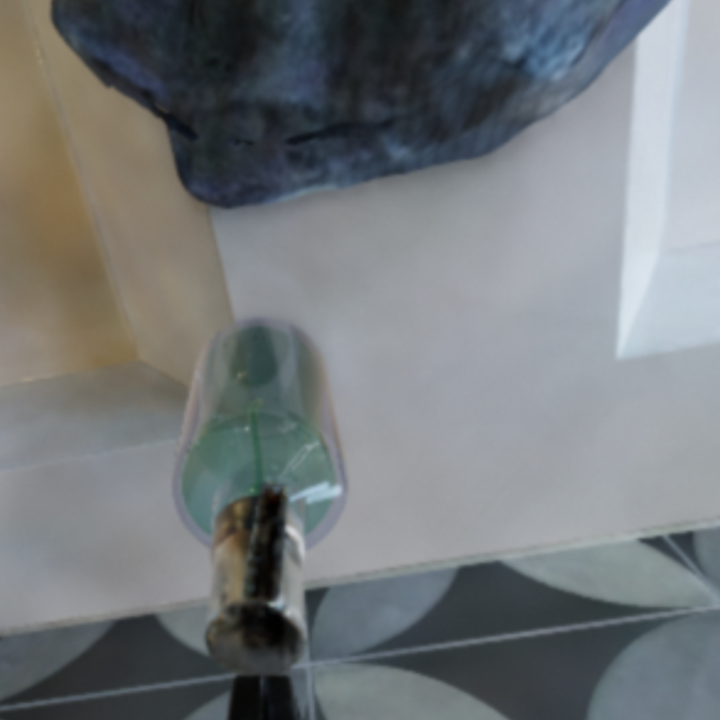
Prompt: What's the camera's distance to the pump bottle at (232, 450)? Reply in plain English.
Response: From the viewpoint of this photo, the pump bottle at (232, 450) is 0.222 metres away.

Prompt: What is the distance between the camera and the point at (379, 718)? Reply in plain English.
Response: The point at (379, 718) appears at a camera distance of 0.306 metres.

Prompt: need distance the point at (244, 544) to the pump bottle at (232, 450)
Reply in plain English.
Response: The distance from the point at (244, 544) to the pump bottle at (232, 450) is 0.047 metres.

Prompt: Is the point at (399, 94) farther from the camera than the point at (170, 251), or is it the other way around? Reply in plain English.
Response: Out of the point at (399, 94) and the point at (170, 251), the one further from the camera is the point at (170, 251).

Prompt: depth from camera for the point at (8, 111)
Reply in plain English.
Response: From the lens, the point at (8, 111) is about 0.386 metres away.

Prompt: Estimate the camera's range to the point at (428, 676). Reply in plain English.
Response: Along the camera's viewing axis, the point at (428, 676) is 0.328 metres out.

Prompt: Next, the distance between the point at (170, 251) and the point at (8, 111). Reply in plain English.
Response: The 3D distance between the point at (170, 251) and the point at (8, 111) comes to 0.150 metres.

